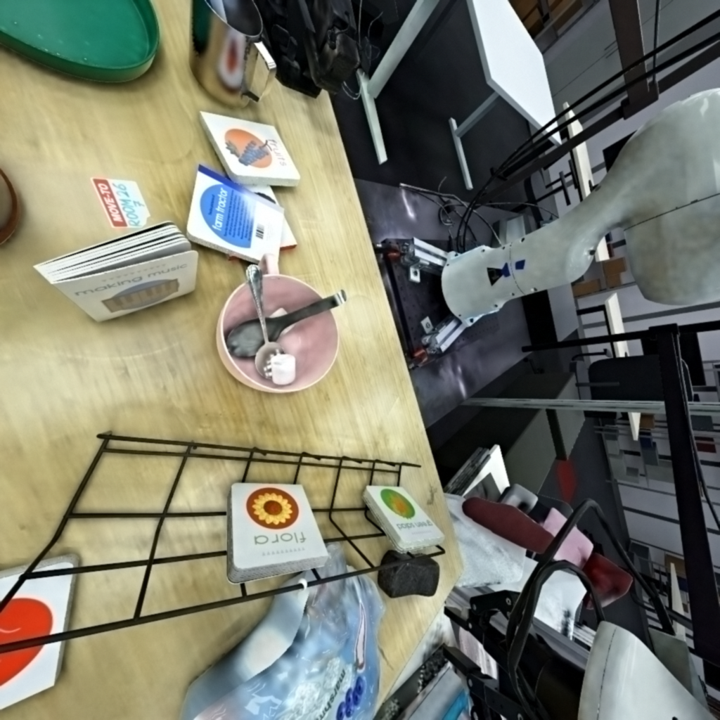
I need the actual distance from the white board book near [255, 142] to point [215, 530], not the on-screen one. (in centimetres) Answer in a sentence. They're about 49.7 centimeters apart.
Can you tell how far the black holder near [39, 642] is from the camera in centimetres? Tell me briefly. Maybe 12.8 centimeters.
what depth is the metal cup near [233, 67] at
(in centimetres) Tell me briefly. Roughly 28.7 centimeters.
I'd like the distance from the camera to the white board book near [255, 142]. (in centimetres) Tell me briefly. 32.7 centimeters or so.
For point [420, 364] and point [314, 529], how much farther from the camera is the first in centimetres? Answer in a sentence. The gap is 30.8 centimeters.
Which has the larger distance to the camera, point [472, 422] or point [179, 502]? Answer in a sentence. Point [472, 422] is deeper.
